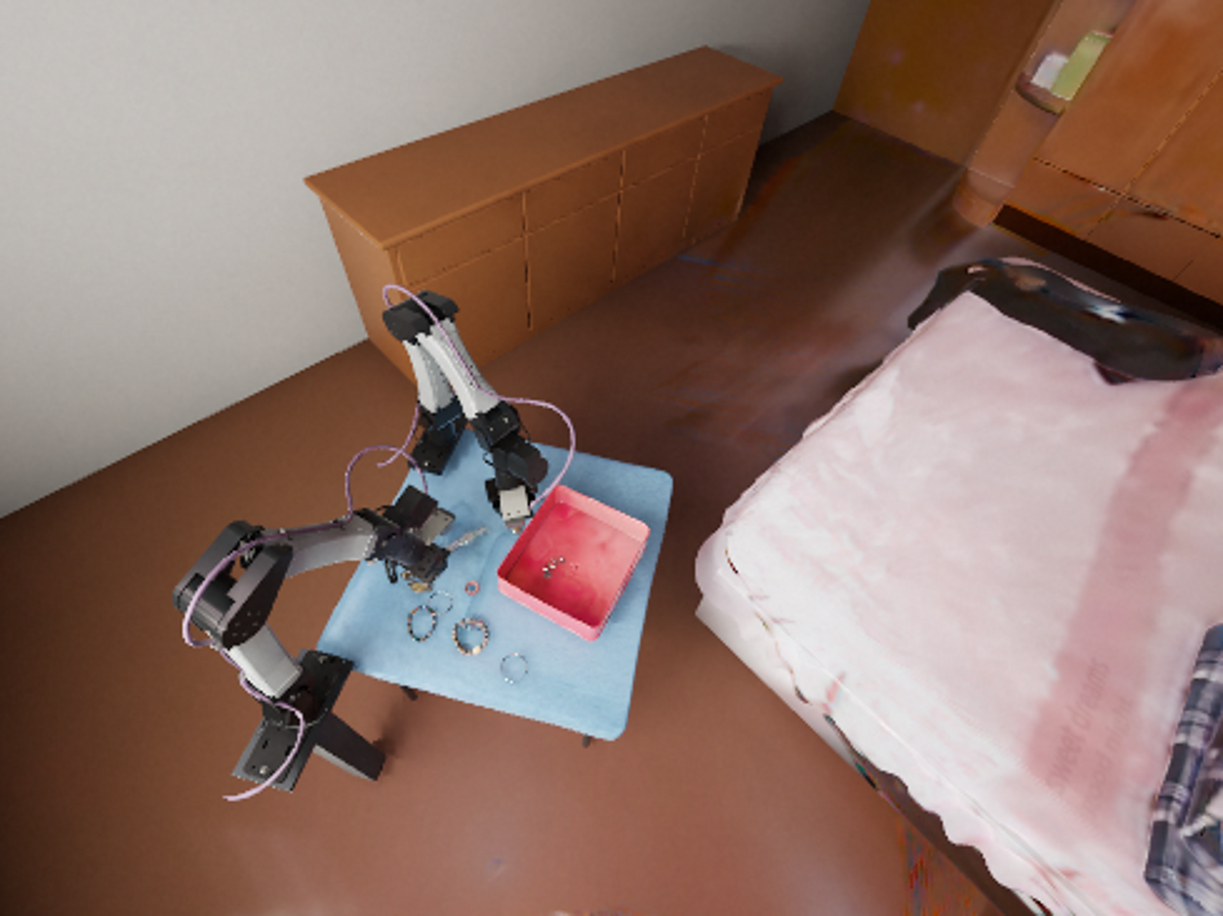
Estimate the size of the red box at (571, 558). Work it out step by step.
Actual size ~ 26.5 cm
Edges: (541, 615), (601, 503)
Size in the image = sqrt((601 - 541)**2 + (615 - 503)**2) = 127 px
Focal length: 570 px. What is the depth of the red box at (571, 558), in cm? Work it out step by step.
Distance from the camera = focal length * actual size / size in the image = 570 * 26.5 / 127 = 118.9 cm
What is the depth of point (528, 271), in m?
2.101
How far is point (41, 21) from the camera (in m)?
1.210
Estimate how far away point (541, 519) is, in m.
1.269
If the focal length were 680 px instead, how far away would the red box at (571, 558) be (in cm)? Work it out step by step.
Distance from the camera = focal length * actual size / size in the image = 680 * 26.5 / 127 = 141.9 cm
